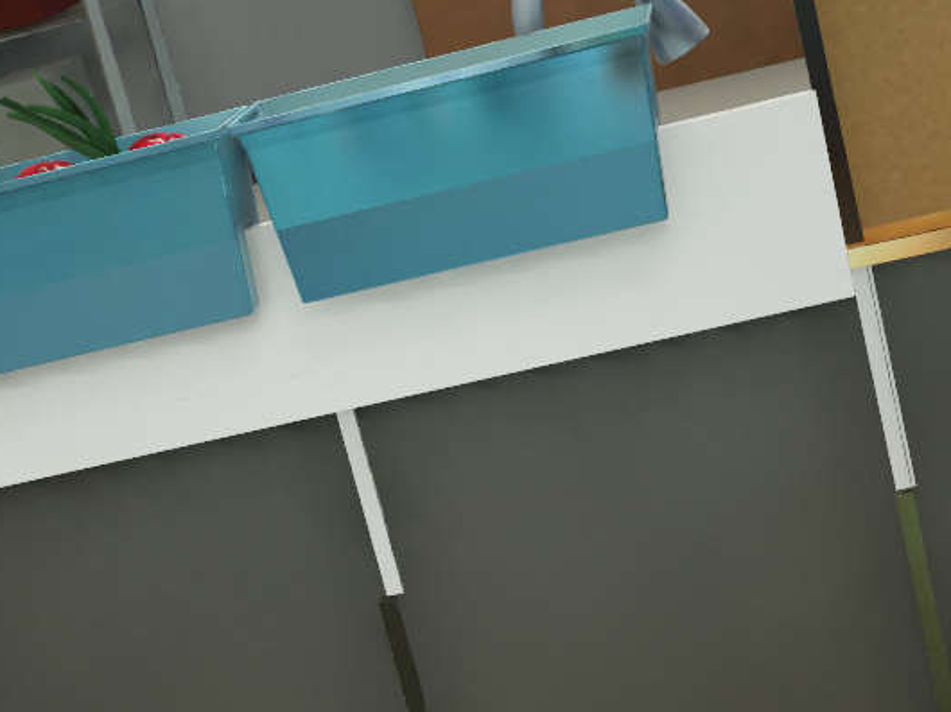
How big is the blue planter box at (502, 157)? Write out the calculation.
Real span ≈ 24.4 cm
Endpoints: (273, 223), (658, 113)
Span in the image = √((658 - 273)² + (223 - 113)²) = 400 px
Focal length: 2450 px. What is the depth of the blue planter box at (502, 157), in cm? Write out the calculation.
Distance from the camera = focal length × real span / span in the image = 2450 × 24.4 / 400 = 149.4 cm
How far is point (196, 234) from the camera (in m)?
1.517
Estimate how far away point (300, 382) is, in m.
1.576
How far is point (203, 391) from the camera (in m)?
1.586
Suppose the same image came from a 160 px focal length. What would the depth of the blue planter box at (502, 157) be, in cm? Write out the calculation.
Distance from the camera = focal length × real span / span in the image = 160 × 24.4 / 400 = 9.8 cm
